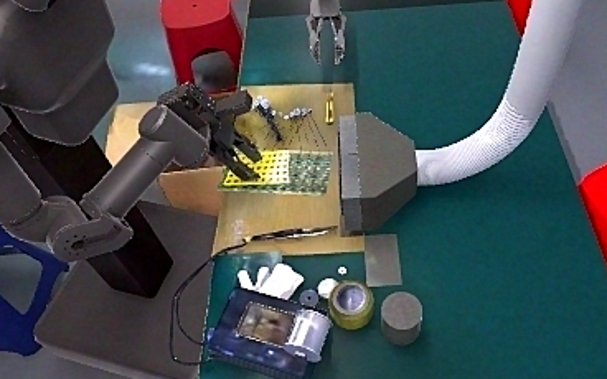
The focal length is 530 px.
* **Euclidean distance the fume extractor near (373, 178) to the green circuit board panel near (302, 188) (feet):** 0.7
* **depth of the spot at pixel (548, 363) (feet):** 3.2
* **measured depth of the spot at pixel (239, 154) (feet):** 4.5
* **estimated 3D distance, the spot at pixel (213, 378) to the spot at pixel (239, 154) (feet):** 1.9
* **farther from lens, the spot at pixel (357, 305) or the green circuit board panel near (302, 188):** green circuit board panel near (302, 188)
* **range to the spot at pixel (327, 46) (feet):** 5.3
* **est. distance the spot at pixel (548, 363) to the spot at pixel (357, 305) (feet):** 1.3
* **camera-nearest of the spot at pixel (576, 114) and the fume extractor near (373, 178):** fume extractor near (373, 178)
